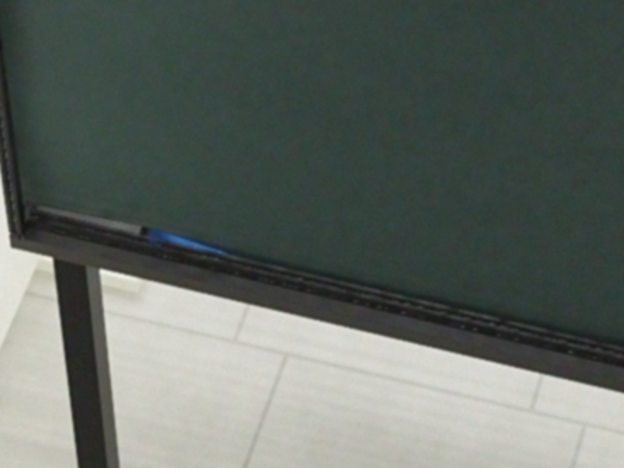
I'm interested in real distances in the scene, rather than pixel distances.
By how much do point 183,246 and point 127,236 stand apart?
0.08 m

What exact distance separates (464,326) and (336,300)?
0.590ft

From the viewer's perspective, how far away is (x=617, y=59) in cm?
380.2

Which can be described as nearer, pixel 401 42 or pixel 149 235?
pixel 401 42

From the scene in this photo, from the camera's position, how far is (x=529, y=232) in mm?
4111

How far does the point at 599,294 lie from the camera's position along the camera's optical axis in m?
4.17

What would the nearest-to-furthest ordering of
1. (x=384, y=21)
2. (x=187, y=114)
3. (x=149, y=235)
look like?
(x=384, y=21) < (x=187, y=114) < (x=149, y=235)

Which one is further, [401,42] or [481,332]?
[481,332]

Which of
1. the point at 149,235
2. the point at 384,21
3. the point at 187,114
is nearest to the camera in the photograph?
the point at 384,21

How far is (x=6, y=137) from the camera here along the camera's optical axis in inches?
166.90

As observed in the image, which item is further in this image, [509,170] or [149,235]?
[149,235]

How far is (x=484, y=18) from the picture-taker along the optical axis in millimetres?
3817

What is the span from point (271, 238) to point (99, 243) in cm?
26.8

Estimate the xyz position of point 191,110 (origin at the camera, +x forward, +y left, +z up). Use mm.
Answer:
(4121, 155, 160)

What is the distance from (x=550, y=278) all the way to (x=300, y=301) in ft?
1.22

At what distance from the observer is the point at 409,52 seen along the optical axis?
12.802ft

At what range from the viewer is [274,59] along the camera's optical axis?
157.03 inches

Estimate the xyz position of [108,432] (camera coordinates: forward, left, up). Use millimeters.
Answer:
(4841, 308, -300)

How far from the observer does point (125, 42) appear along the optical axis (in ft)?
13.30

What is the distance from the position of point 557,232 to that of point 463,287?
8.18 inches

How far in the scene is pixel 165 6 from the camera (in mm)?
3974

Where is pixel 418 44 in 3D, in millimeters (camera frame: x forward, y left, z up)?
(3886, -129, 231)

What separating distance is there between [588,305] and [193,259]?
0.56 m
